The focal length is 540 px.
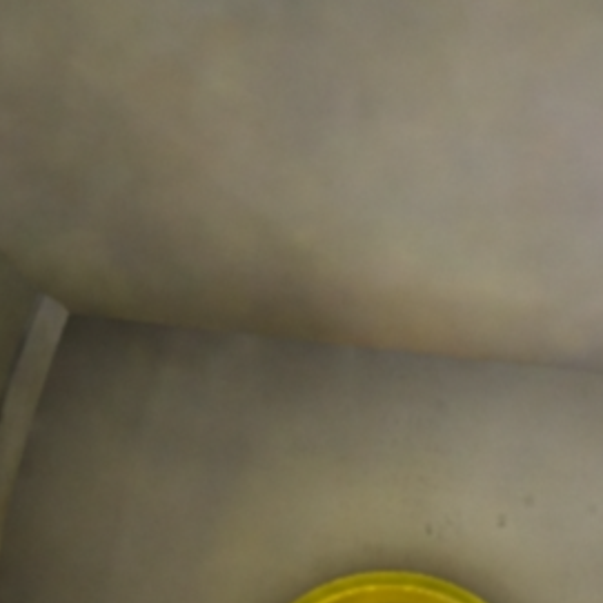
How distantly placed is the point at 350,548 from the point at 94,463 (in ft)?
0.26

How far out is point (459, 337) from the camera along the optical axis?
14.2 centimetres

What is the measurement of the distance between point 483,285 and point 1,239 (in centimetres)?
13.4

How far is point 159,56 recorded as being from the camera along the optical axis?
0.08m

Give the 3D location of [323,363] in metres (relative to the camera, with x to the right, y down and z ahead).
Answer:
(0.006, 0.018, 0.159)

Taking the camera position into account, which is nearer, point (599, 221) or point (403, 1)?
point (403, 1)

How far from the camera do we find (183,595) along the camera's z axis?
0.428 feet

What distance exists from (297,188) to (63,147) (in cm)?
5.1

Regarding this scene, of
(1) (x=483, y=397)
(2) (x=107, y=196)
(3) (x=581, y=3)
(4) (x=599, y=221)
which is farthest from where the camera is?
(1) (x=483, y=397)

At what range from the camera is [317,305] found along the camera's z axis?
143mm

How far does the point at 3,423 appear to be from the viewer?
152 millimetres

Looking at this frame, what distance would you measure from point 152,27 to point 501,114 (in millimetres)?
56

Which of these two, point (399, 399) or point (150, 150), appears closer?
point (150, 150)

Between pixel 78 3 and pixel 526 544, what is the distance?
15.4 centimetres

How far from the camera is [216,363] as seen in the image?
0.538 ft

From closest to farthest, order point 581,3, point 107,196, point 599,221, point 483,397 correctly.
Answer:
point 581,3
point 599,221
point 107,196
point 483,397

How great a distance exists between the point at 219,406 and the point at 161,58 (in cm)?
10.3

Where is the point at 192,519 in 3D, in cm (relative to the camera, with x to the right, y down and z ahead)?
(-3.2, 5.9, 14.1)

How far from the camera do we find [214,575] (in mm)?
132

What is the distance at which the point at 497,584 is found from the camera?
12.0 cm

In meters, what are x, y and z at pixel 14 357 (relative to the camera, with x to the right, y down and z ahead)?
(-0.094, 0.017, 0.160)

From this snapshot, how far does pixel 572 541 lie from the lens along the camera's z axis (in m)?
0.12

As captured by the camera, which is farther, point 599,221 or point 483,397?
point 483,397
